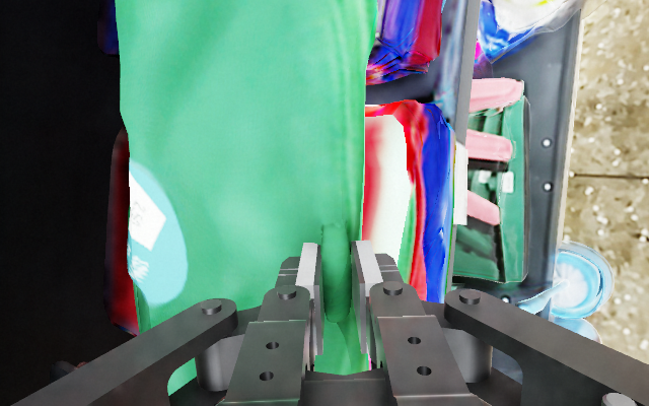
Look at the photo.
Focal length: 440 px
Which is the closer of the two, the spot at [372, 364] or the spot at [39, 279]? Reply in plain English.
The spot at [372, 364] is nearer.

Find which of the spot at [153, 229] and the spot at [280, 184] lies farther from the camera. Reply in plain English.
The spot at [153, 229], it's more distant.

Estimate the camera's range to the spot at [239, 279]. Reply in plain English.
Estimated at 18.6 cm.

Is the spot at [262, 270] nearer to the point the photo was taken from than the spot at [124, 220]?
Yes

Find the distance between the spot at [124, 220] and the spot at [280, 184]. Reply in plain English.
The distance is about 34.6 cm.

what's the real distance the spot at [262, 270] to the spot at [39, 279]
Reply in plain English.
Around 43.7 cm.

